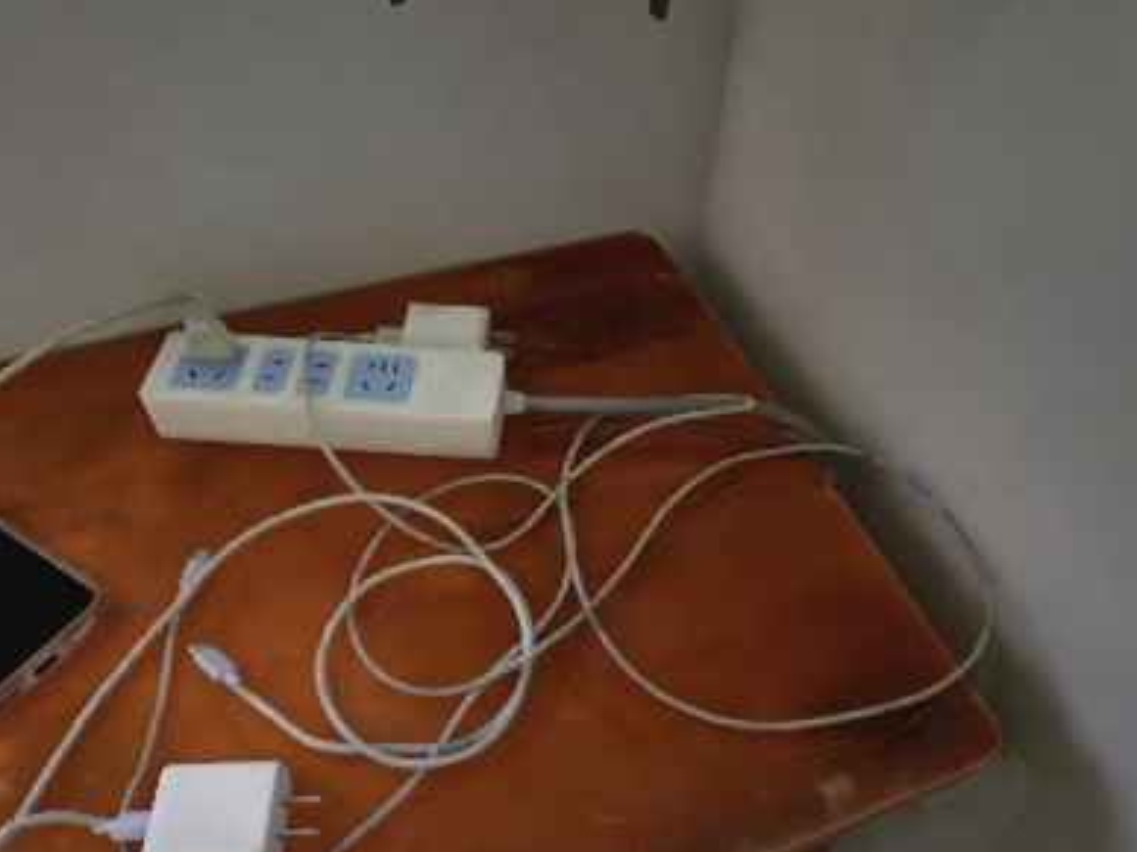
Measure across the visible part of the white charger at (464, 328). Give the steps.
True size ≈ 5.9 cm
Edges: (406, 322), (510, 334)
Size in pixels = sqrt((510 - 406)^2 + (334 - 322)^2) = 105 px
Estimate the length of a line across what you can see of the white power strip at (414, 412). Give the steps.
True size ≈ 5.9 cm
Edges: (412, 455), (419, 346)
Size in pixels = sqrt((419 - 412)^2 + (455 - 346)^2) = 109 px
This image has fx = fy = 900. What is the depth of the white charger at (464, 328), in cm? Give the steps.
Distance from the camera = focal length * true size / size in pixels = 900 * 5.9 / 105 = 50.6 cm
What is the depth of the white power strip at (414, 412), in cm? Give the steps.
Distance from the camera = focal length * true size / size in pixels = 900 * 5.9 / 109 = 48.7 cm
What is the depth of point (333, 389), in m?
0.464
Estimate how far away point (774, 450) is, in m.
0.491
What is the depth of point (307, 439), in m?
0.474
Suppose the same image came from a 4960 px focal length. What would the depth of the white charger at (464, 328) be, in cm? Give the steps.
Distance from the camera = focal length * true size / size in pixels = 4960 * 5.9 / 105 = 278.7 cm
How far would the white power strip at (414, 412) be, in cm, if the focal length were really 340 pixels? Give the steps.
Distance from the camera = focal length * true size / size in pixels = 340 * 5.9 / 109 = 18.4 cm
